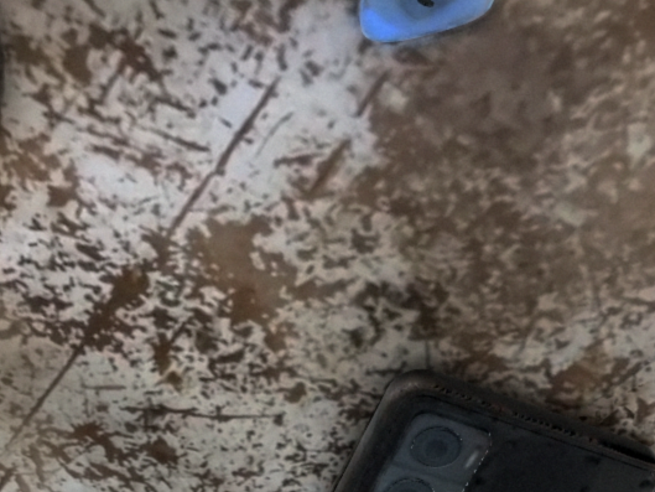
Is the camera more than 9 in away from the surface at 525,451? No.
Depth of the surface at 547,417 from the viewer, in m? 0.120 m.
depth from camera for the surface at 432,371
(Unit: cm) 12.0 cm.
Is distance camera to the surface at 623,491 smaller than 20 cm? Yes.
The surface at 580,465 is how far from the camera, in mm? 121 mm.
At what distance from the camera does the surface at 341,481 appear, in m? 0.132 m.
